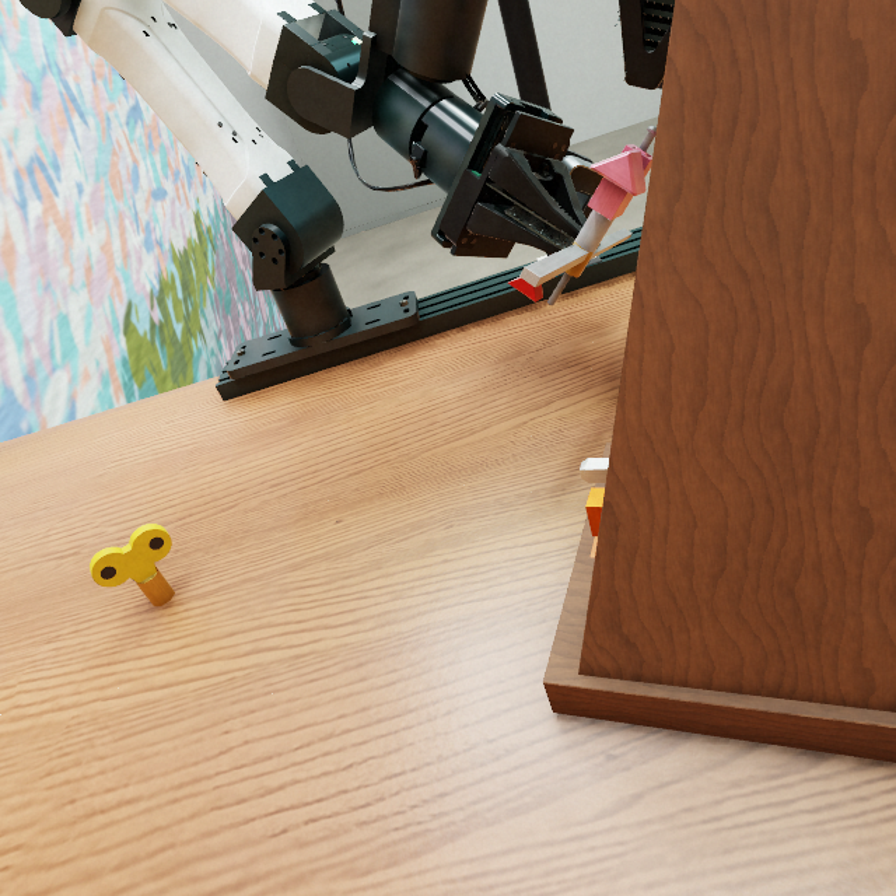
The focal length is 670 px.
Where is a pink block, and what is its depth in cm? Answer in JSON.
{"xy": [623, 184], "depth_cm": 35.1}
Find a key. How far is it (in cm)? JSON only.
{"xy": [137, 562], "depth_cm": 42.5}
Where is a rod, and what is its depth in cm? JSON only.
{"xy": [590, 237], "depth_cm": 39.4}
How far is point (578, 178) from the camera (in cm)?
48.8
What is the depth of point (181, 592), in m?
0.447
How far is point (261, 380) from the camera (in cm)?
67.7
